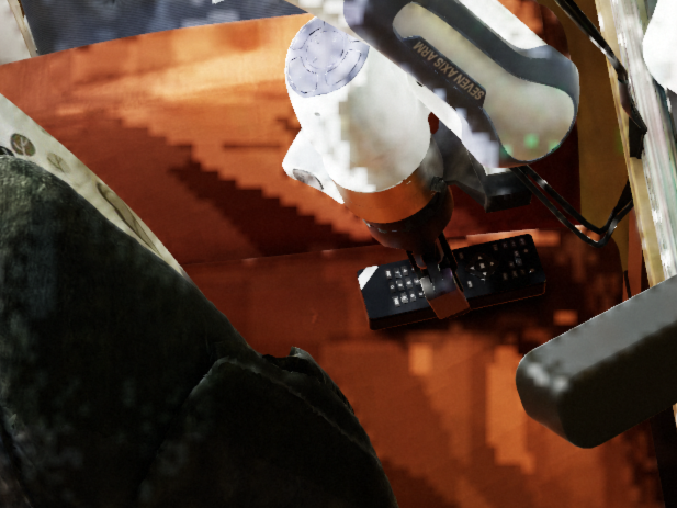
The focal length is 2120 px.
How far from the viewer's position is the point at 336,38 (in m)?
1.571

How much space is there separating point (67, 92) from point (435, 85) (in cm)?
44.0

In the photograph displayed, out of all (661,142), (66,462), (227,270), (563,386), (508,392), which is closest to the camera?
(563,386)

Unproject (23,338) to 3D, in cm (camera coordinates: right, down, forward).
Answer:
(-19.9, 5.3, 134.0)

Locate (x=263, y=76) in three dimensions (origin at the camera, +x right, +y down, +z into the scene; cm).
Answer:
(-6.3, -15.0, 179.3)

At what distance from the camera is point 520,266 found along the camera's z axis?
1853 millimetres

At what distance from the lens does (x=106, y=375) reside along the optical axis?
53.48 inches

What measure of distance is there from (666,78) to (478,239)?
0.393 meters

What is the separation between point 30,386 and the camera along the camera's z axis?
1.339 m

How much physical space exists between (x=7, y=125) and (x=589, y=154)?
1164 mm

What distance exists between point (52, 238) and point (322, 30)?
12.79 inches

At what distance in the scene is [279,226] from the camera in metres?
1.925

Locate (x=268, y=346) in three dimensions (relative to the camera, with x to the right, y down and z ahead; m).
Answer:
(-0.061, 0.080, 1.851)

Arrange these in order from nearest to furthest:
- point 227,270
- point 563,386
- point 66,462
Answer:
point 563,386
point 66,462
point 227,270

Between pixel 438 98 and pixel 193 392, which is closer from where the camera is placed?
pixel 193 392

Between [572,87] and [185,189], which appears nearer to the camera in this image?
[572,87]

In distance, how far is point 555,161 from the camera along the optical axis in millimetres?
1874

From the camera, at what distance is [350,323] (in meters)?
1.862

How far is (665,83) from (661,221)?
0.126m

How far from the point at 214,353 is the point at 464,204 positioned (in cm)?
57.3

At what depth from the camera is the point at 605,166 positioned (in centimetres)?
259.8

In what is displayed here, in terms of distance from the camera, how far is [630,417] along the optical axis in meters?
0.768

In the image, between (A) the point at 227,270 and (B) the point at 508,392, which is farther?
(A) the point at 227,270
